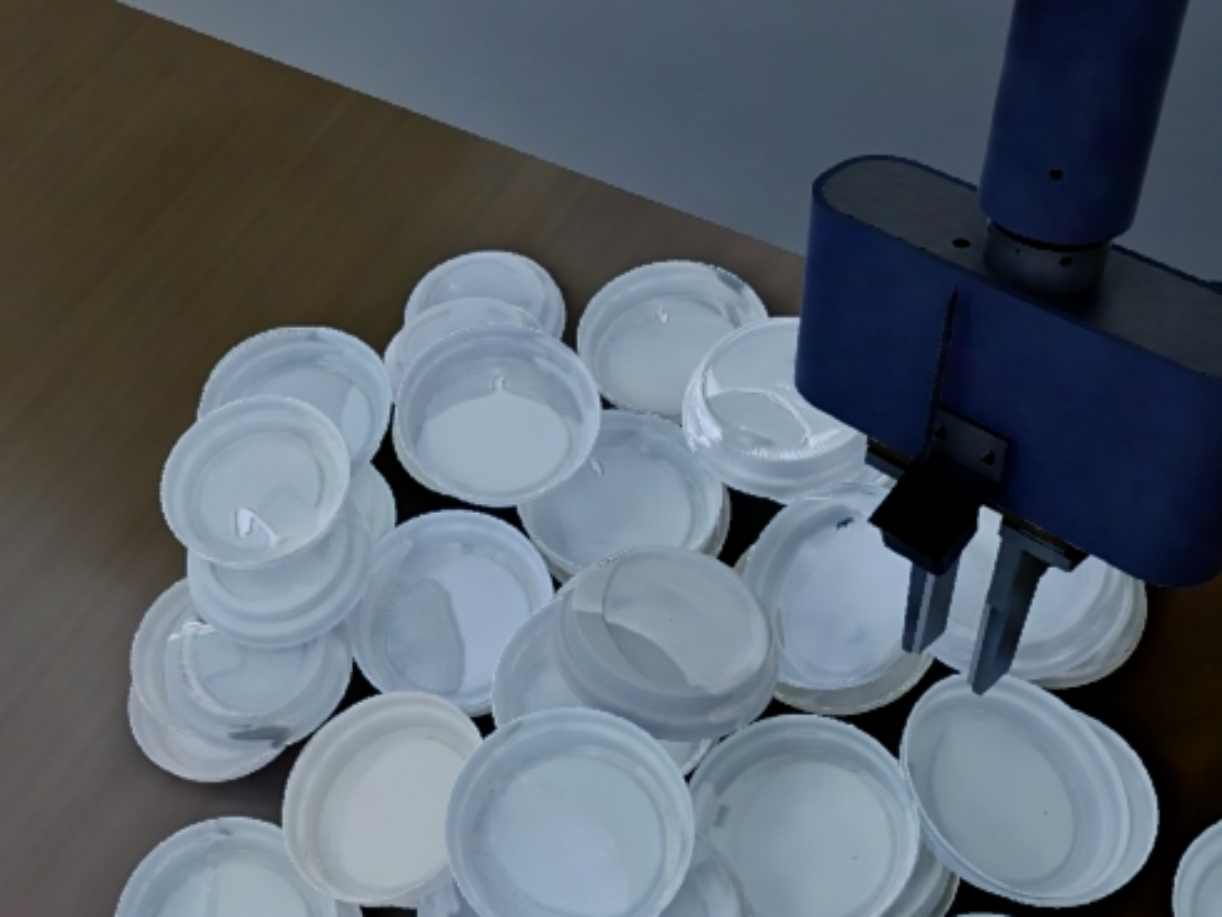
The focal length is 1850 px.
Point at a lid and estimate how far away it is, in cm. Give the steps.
Position in the image: (386, 793)
Endpoints: (353, 904), (400, 692)
Span in pixels = sqrt((400 - 353)**2 + (904 - 692)**2) = 217 px
True span ~ 8.8 cm
Distance = focal length * true span / span in pixels = 1850 * 8.8 / 217 = 75.0 cm
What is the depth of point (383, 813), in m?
0.74
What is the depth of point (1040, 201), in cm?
55.0
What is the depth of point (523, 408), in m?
0.83
